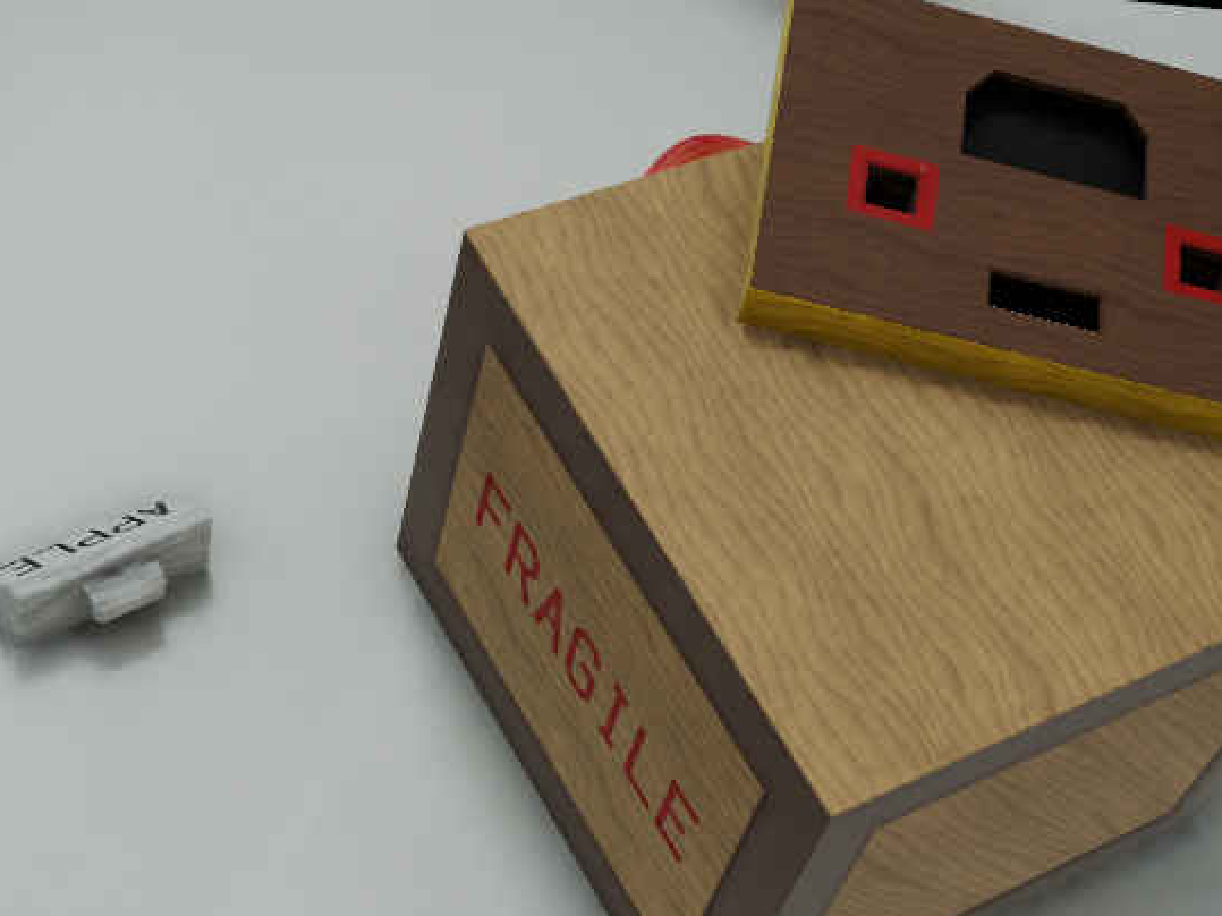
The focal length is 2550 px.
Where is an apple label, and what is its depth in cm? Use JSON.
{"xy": [171, 533], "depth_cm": 78.9}
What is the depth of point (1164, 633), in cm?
69.3
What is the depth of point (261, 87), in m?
0.936
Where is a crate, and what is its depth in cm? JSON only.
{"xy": [844, 572], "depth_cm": 67.7}
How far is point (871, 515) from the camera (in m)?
0.690
